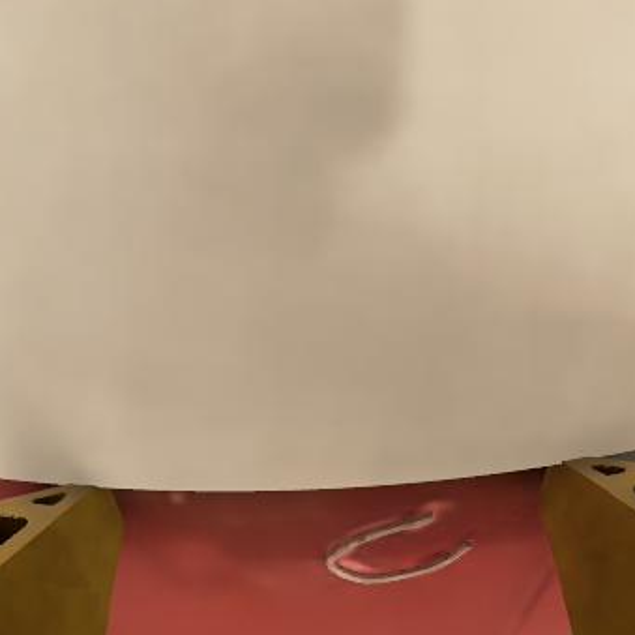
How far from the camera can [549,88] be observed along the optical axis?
6.0 centimetres

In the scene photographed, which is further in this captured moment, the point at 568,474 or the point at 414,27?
the point at 568,474

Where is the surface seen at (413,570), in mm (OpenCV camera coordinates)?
(23, 60, 105)

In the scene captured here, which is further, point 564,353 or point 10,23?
point 564,353

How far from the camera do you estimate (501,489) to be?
0.096m

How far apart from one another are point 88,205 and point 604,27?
82 mm

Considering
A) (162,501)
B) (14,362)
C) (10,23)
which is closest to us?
(10,23)

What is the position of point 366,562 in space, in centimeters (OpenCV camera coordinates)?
(1.1, 5.8, 10.5)

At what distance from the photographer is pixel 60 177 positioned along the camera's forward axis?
6.4cm

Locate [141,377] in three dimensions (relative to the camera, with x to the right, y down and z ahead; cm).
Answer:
(-2.9, 1.0, 7.6)

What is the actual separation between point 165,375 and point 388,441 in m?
0.038

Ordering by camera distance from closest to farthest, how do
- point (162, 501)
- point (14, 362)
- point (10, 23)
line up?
1. point (10, 23)
2. point (14, 362)
3. point (162, 501)

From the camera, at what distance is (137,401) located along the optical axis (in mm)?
78

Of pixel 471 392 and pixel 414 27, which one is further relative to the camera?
pixel 471 392

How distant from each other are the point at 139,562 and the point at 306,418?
6.6cm

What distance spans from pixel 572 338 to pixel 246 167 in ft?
0.191

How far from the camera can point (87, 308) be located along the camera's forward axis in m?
0.071

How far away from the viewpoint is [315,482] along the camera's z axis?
0.084m

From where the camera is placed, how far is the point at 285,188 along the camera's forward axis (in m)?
0.065

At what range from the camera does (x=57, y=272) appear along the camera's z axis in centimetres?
6.9

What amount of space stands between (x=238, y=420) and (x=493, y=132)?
0.059 m

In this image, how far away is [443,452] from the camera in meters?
0.082

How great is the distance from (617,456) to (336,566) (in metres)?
0.075
